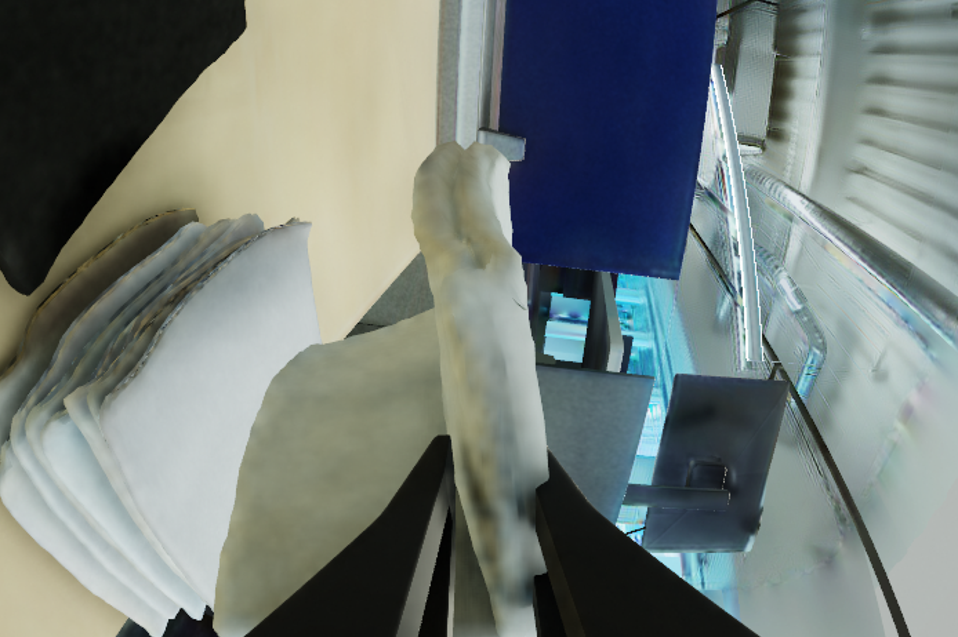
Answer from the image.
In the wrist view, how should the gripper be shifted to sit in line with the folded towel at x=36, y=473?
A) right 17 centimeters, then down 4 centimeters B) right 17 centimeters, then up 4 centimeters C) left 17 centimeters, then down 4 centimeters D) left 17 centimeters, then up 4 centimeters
C) left 17 centimeters, then down 4 centimeters
